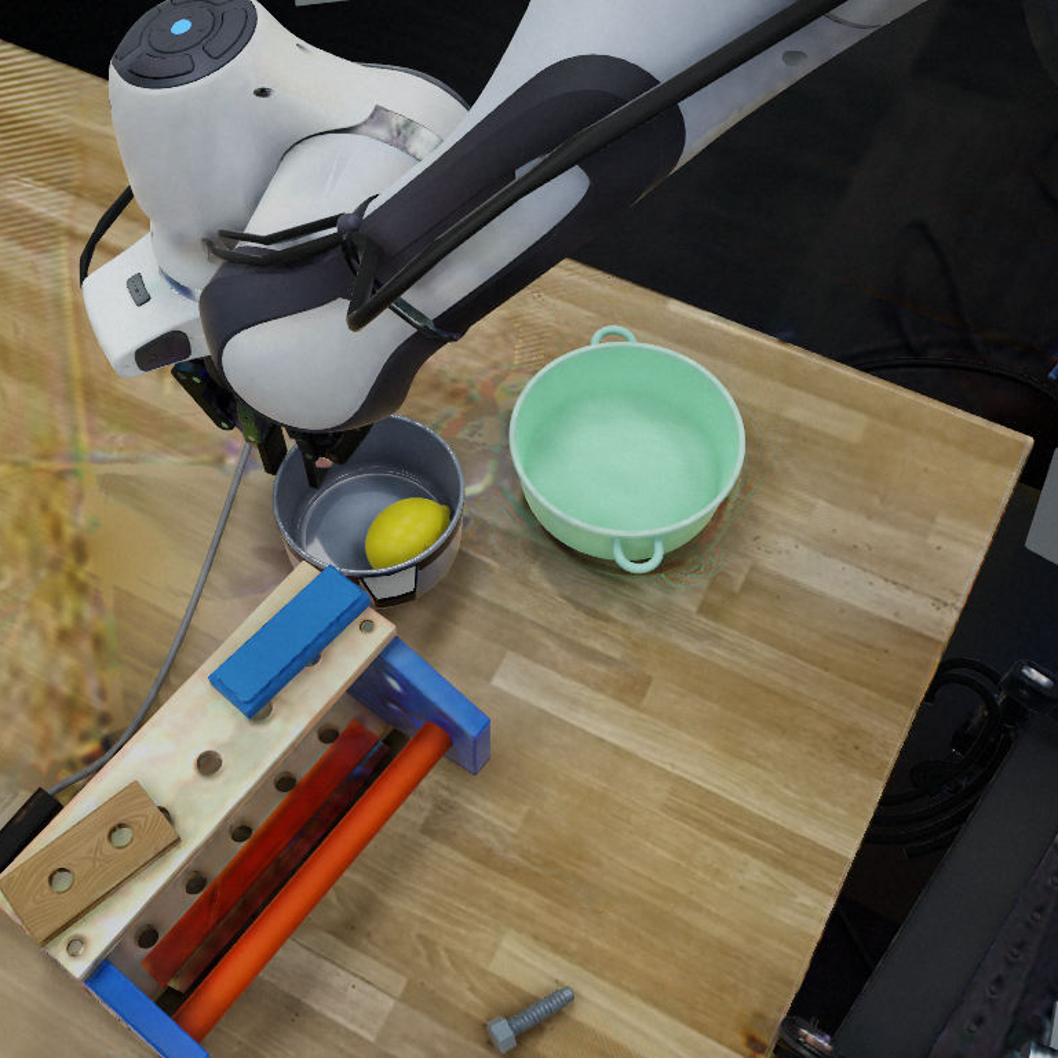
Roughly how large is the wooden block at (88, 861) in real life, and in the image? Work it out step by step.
Actual span: about 8.7 cm
Opposite edges: (17, 916), (159, 808)
Span in the image = sqrt((159 - 17)^2 + (916 - 808)^2) = 178 px
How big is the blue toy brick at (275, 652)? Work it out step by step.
Actual span: about 9.5 cm
Opposite edges: (227, 699), (351, 581)
Span in the image = sqrt((351 - 227)^2 + (699 - 581)^2) = 171 px
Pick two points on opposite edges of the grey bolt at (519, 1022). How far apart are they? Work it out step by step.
Actual span: about 5.3 cm
Opposite edges: (491, 1040), (571, 990)
Span in the image = sqrt((571 - 491)^2 + (1040 - 990)^2) = 94 px
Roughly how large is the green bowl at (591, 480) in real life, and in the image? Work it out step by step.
Actual span: about 15.6 cm
Opposite edges: (530, 380), (713, 513)
Span in the image = sqrt((713 - 530)^2 + (513 - 380)^2) = 226 px
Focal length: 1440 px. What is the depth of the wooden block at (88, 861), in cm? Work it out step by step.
Depth = focal length * actual span / span in the image = 1440 * 8.7 / 178 = 70.4 cm
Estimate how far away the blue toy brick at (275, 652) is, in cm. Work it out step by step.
Depth = focal length * actual span / span in the image = 1440 * 9.5 / 171 = 80.0 cm
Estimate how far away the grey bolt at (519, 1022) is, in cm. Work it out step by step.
Depth = focal length * actual span / span in the image = 1440 * 5.3 / 94 = 81.2 cm
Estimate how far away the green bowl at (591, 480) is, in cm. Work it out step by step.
Depth = focal length * actual span / span in the image = 1440 * 15.6 / 226 = 99.4 cm
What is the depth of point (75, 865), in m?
0.737
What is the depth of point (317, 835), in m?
0.862
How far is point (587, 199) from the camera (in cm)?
51.8
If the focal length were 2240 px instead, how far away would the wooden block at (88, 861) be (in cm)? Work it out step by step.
Depth = focal length * actual span / span in the image = 2240 * 8.7 / 178 = 109.5 cm
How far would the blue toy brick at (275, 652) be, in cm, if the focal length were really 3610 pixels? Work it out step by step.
Depth = focal length * actual span / span in the image = 3610 * 9.5 / 171 = 200.6 cm
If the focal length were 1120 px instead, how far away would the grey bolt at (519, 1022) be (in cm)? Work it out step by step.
Depth = focal length * actual span / span in the image = 1120 * 5.3 / 94 = 63.1 cm
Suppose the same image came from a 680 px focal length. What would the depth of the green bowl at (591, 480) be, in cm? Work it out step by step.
Depth = focal length * actual span / span in the image = 680 * 15.6 / 226 = 46.9 cm
